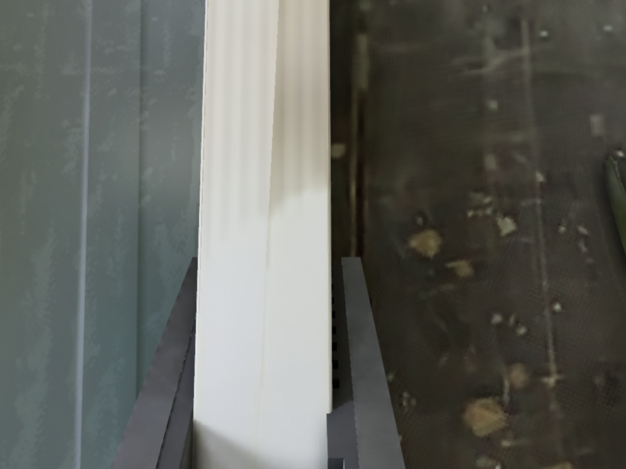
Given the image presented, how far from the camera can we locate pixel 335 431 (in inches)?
3.11

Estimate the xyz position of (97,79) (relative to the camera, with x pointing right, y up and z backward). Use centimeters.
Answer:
(-8.0, 5.8, -22.4)

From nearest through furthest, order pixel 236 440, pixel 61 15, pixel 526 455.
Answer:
pixel 236 440 → pixel 526 455 → pixel 61 15

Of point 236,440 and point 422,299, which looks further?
point 422,299

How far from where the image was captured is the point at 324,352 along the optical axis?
83 millimetres

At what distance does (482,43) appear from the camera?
0.750 feet

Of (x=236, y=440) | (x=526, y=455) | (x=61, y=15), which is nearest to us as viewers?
(x=236, y=440)

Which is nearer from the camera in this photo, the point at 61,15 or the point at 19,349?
the point at 19,349

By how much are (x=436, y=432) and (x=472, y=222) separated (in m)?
0.074

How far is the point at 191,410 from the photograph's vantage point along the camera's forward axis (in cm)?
8.2

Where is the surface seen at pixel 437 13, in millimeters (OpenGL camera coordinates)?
(47, 84, -231)

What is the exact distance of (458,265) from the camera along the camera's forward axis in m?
0.215

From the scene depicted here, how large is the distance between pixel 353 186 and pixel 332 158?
13 mm

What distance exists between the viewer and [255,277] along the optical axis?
85 mm

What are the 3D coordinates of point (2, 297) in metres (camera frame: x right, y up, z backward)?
(-0.109, -0.022, -0.212)

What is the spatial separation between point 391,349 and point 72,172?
0.131 metres

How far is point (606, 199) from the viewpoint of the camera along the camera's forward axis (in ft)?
0.719

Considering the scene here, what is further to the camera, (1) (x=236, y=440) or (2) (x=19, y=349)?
(2) (x=19, y=349)

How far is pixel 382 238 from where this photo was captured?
216 millimetres

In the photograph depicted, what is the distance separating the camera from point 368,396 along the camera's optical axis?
84mm

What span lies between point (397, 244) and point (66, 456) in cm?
13.4

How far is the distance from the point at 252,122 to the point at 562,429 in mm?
171

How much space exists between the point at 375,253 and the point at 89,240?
0.333ft
